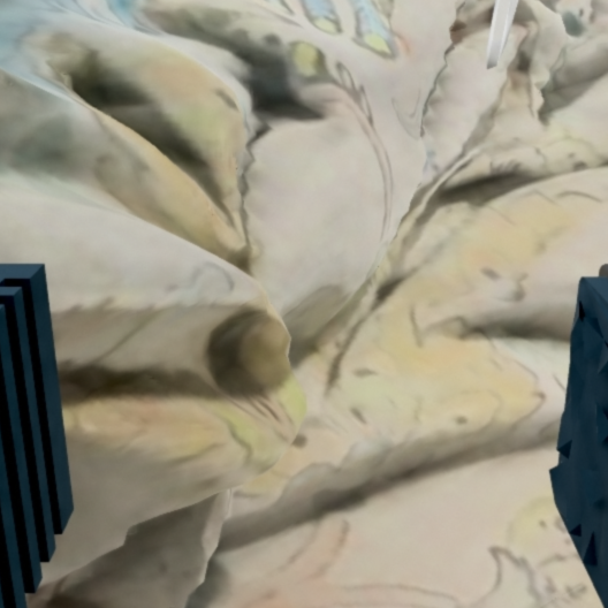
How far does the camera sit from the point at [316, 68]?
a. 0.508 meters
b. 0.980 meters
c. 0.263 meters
c
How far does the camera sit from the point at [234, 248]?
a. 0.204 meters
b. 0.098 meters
a
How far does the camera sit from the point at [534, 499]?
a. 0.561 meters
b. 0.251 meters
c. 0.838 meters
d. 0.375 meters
b
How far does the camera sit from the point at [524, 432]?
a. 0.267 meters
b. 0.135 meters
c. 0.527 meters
a
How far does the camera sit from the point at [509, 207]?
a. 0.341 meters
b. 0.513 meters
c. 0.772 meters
a
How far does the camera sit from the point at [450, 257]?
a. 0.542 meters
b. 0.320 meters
b
